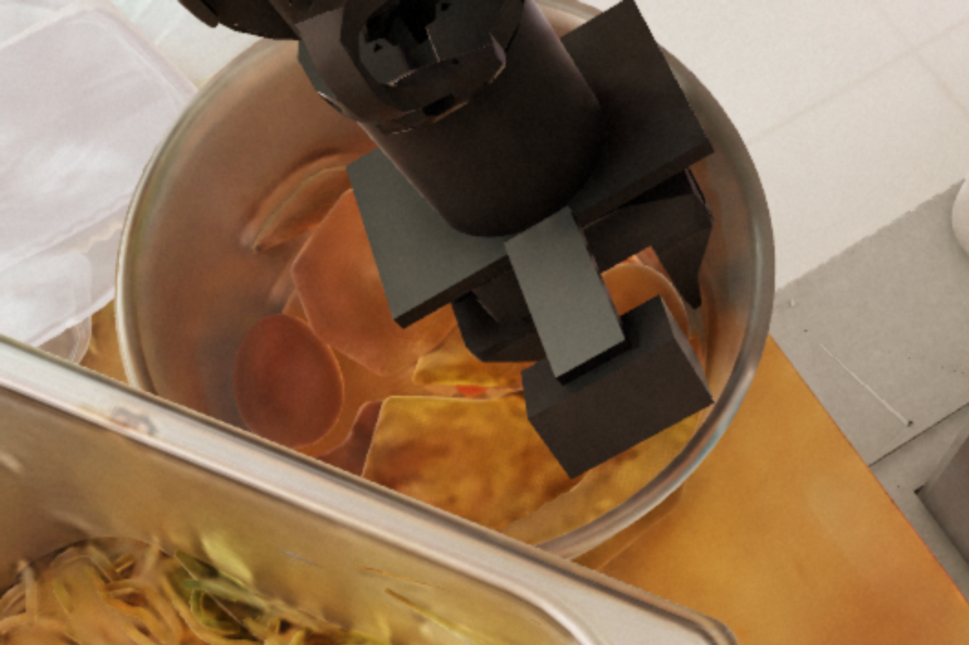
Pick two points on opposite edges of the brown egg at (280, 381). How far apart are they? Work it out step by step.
True size ≈ 3.7 cm
Endpoints: (233, 381), (342, 381)
Size in pixels = 342 - 233 = 109 px
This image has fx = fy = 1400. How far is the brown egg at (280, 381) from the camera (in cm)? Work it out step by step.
Distance from the camera = focal length · true size / size in pixels = 1400 · 3.7 / 109 = 47.5 cm
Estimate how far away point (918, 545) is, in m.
0.492
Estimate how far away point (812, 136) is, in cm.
140.2
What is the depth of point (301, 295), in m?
0.486
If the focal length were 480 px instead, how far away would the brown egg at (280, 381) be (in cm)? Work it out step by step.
Distance from the camera = focal length · true size / size in pixels = 480 · 3.7 / 109 = 16.3 cm
